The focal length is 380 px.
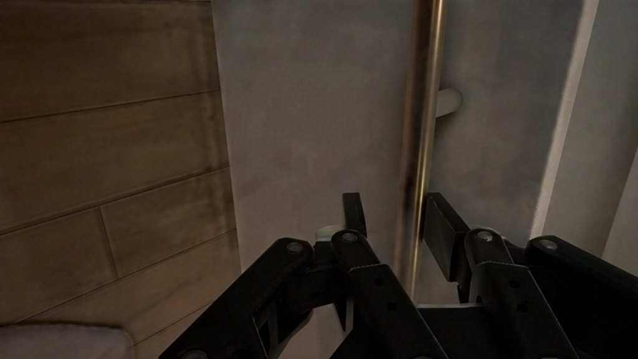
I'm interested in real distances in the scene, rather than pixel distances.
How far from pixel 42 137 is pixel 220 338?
800 millimetres

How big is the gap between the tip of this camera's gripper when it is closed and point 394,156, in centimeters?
3.6

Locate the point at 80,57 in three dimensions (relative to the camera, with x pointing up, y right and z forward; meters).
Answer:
(0.232, -0.452, 0.713)

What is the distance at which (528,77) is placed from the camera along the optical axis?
0.141 meters

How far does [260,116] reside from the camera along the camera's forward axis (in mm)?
271

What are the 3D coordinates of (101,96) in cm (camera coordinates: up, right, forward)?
(16.7, -43.6, 75.7)

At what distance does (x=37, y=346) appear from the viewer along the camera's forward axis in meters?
0.776

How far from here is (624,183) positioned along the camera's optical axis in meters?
0.404

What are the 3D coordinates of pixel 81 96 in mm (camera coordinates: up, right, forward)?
(161, -461, 731)

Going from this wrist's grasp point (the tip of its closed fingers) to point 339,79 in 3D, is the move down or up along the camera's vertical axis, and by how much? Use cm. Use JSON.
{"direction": "up", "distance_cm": 6.9}

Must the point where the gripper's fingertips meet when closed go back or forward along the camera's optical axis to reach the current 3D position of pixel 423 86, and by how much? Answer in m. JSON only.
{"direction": "back", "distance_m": 0.033}

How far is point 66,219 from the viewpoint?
770mm

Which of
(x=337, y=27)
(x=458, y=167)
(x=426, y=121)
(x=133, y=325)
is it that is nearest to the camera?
(x=426, y=121)

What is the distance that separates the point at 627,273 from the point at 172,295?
104.9 cm

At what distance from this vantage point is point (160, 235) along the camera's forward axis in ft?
3.048

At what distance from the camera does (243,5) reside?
24.9 centimetres

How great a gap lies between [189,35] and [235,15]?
0.672 meters

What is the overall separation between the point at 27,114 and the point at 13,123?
2.7 centimetres

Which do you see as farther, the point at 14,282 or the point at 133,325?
the point at 133,325

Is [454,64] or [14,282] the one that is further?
[14,282]

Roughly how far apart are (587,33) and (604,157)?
35.1cm

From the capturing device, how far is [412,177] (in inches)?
6.04

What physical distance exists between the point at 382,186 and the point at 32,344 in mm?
900

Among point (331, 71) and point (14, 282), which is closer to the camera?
point (331, 71)

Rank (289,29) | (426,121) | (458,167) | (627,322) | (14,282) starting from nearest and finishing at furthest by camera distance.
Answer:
(627,322) < (426,121) < (458,167) < (289,29) < (14,282)

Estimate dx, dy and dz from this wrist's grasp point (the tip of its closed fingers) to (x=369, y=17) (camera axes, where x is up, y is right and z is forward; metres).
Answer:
(0.093, -0.008, 0.011)

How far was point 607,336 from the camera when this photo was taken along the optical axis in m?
0.105
